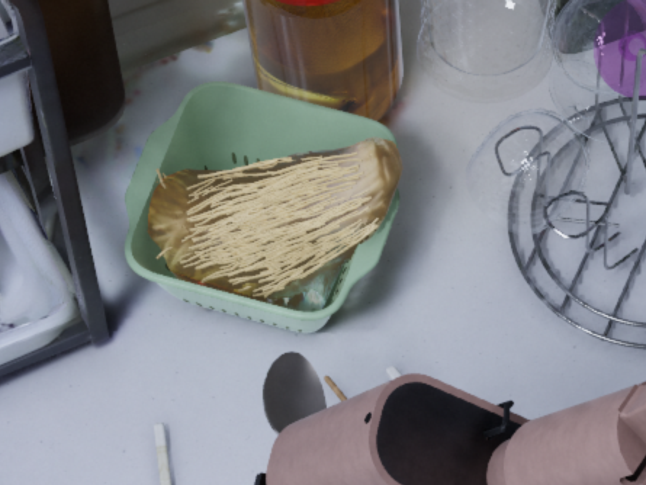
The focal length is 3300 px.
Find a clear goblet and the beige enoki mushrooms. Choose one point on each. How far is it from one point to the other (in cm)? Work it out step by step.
Clear goblet: at (549, 144), depth ≈ 172.5 cm
Beige enoki mushrooms: at (286, 247), depth ≈ 172.7 cm
Difference in the image plane ≈ 14.8 cm
Depth difference = 172.7 − 172.5 = 0.2 cm
Straight-line distance = √(difference in the image plane² + depth difference²) = √(14.8² + 0.2²) = 14.8 cm
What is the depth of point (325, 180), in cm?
172.1
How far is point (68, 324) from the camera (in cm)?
174.1
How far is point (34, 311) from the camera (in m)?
1.753
